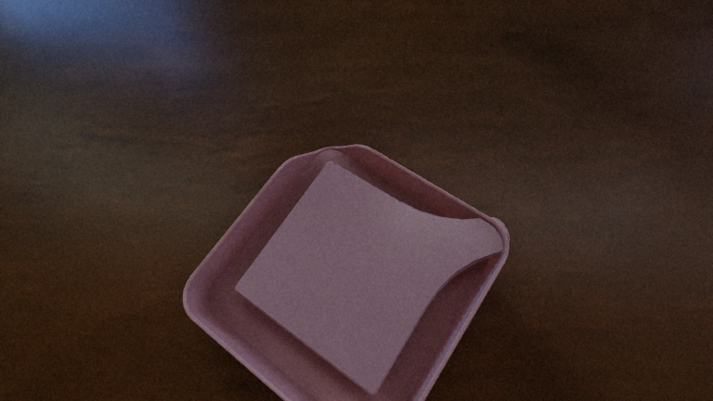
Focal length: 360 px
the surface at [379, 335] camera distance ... 8.2 cm.
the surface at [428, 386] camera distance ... 7.7 cm.
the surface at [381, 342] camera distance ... 8.2 cm.
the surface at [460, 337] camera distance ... 8.0 cm.
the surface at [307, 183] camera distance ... 10.6 cm.
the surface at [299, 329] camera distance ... 8.4 cm.
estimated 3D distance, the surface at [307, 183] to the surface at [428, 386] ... 6.1 cm.
